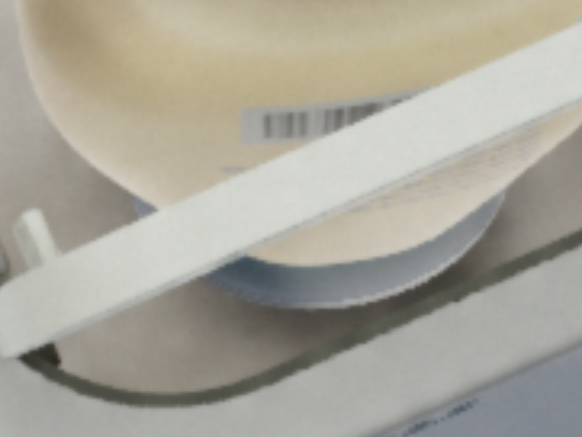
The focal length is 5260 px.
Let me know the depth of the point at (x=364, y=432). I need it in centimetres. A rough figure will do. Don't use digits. fifty-three centimetres
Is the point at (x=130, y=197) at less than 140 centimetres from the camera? yep
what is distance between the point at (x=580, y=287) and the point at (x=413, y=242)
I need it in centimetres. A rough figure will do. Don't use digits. thirteen centimetres
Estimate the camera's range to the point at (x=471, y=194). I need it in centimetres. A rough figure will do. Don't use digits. sixty-three centimetres
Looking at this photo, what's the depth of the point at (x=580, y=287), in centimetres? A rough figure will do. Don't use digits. fifty-three centimetres
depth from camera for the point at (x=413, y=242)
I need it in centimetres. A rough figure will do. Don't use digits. sixty-six centimetres
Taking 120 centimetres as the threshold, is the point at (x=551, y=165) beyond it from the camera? nope
